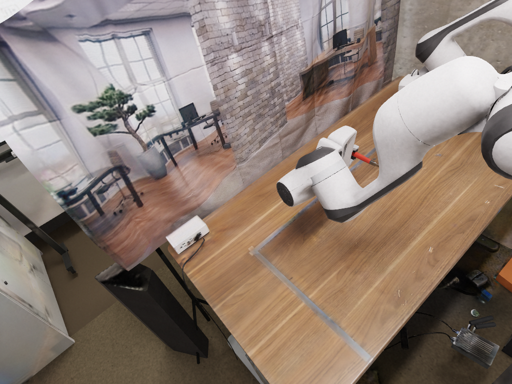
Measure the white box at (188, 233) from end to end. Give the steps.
True size ≈ 14.1 cm
Edges: (171, 246), (204, 222)
Size in the image = √((204 - 171)² + (246 - 222)²) = 41 px
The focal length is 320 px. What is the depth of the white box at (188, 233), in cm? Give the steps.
Depth = focal length × true size / size in the image = 320 × 14.1 / 41 = 110.0 cm
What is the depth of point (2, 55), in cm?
71.9
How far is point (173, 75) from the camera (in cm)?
97.7
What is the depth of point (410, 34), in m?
1.53
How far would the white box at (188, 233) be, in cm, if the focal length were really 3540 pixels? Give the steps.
Depth = focal length × true size / size in the image = 3540 × 14.1 / 41 = 1217.4 cm
